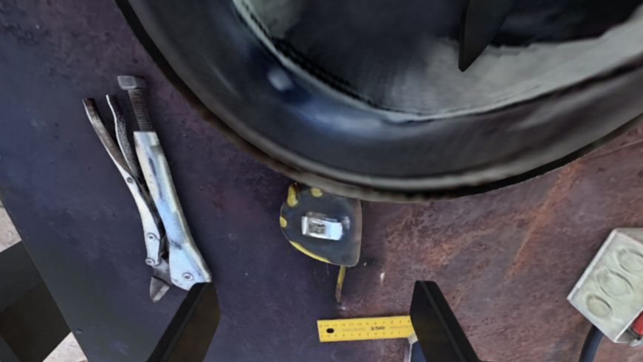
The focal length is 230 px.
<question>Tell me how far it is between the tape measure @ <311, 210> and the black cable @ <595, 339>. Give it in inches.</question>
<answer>14.7 in.</answer>
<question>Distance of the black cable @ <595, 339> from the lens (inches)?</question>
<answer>10.9 in.</answer>
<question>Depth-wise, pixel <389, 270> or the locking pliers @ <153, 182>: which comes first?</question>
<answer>The locking pliers @ <153, 182>.</answer>
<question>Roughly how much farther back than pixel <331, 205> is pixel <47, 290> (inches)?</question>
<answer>8.0 in.</answer>
